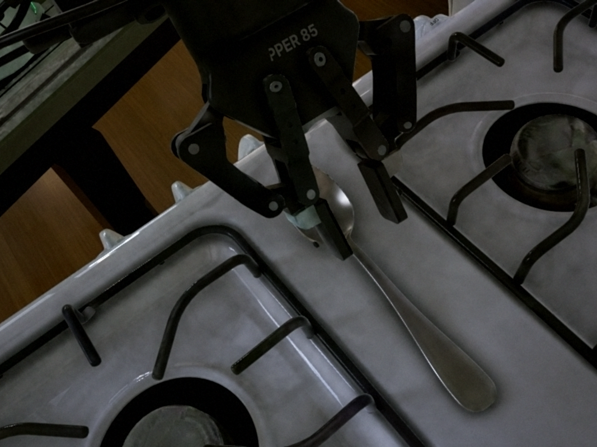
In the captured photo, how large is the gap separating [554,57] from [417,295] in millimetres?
199

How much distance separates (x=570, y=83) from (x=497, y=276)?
0.199 meters

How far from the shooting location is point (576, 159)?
35.5cm

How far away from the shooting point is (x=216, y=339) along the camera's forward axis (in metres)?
0.385

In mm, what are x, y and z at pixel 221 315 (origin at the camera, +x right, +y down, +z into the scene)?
(-52, 63, 394)

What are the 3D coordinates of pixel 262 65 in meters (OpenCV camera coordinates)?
(-0.017, -0.074, 0.269)

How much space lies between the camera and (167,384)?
0.432 meters

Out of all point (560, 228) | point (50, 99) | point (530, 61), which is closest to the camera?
point (560, 228)

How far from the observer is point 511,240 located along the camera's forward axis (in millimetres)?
389

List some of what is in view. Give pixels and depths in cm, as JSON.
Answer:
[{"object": "silver spoon", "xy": [456, 364], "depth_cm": 32.3}, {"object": "black burner grate", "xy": [527, 299], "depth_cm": 34.0}]

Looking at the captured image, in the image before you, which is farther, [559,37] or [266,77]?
[559,37]

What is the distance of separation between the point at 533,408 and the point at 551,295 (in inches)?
3.35

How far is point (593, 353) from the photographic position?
1.041 feet

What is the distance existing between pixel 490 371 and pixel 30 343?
0.286 meters

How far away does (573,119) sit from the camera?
409mm

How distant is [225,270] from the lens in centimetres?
35.3

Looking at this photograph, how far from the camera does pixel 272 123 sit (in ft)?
0.907

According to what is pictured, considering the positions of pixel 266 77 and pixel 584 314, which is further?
pixel 584 314
